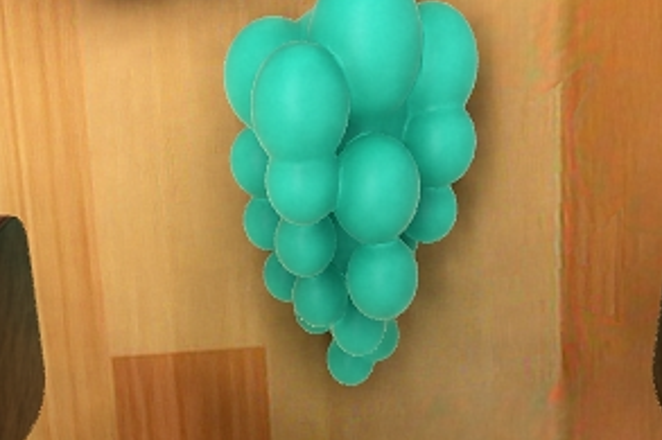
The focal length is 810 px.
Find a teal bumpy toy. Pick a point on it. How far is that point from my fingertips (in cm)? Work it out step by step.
Where the fingertips would meet: pixel (333, 279), depth ~ 8.7 cm
Teal bumpy toy: pixel (337, 120), depth ~ 11.6 cm
Ahead = object depth - fingertip depth = 11.6 - 8.7 = 2.9 cm
Right of the fingertips ~ 0.1 cm
Down from the fingertips ~ -1.9 cm
Straight-line distance = sqrt(ahead**2 + right**2 + down**2) = sqrt(2.9**2 + 0.1**2 + (-1.9)**2) = 3.5 cm
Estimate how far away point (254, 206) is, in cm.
13.9
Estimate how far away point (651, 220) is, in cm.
16.3
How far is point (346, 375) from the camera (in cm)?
15.2
